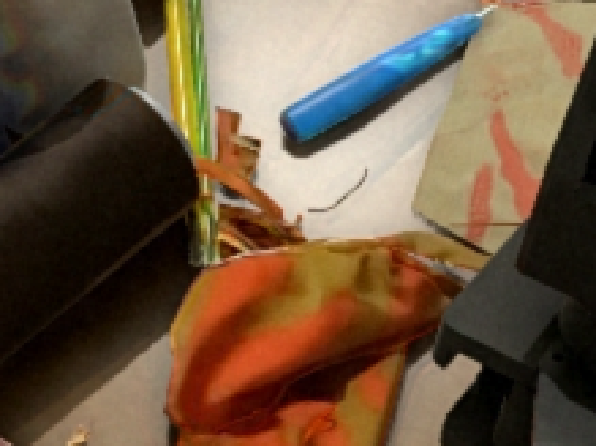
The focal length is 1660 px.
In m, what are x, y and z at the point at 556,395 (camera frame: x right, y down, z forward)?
(0.060, 0.040, 0.386)

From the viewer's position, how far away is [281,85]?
0.601 m

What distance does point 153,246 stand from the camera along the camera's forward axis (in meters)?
0.562

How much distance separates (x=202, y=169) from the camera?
0.559m

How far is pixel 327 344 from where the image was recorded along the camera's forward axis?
51.3 cm

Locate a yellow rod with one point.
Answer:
(175, 17)

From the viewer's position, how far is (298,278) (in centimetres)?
53.1

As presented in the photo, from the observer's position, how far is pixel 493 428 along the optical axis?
422 mm

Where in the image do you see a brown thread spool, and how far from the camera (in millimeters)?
[99,142], 522 millimeters

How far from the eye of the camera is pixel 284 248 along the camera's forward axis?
540mm

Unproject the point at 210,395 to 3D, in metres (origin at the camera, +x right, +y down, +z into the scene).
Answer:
(-0.026, 0.053, 0.505)

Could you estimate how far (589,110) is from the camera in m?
0.370
